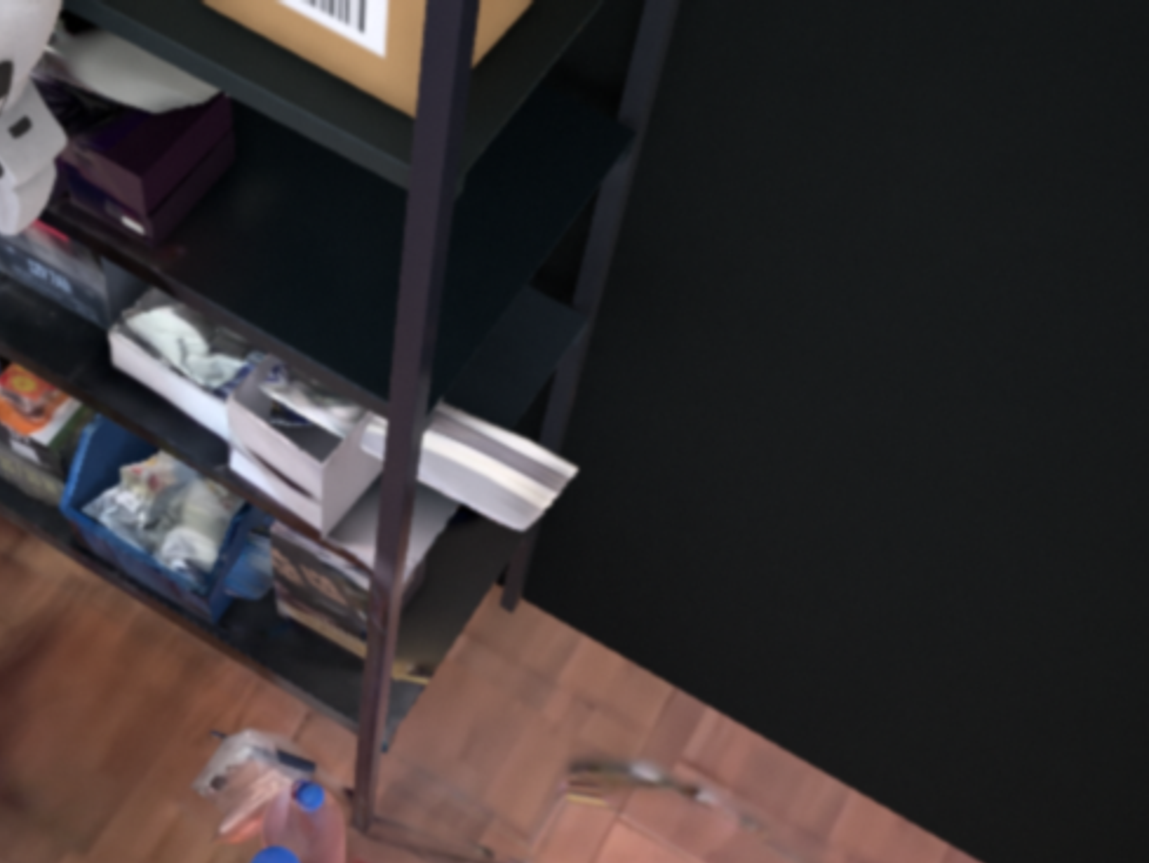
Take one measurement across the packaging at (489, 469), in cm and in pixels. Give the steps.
True size ≈ 9.0 cm
Endpoints: (470, 507), (509, 432)
Size in pixels = √((509 - 470)² + (507 - 432)²) = 85 px
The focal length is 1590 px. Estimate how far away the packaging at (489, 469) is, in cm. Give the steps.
Distance = focal length × true size / size in pixels = 1590 × 9.0 / 85 = 168.4 cm
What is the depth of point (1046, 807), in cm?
212.6
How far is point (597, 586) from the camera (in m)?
2.347
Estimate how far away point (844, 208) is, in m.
1.518
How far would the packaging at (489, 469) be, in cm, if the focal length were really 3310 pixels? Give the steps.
Distance = focal length × true size / size in pixels = 3310 × 9.0 / 85 = 350.5 cm
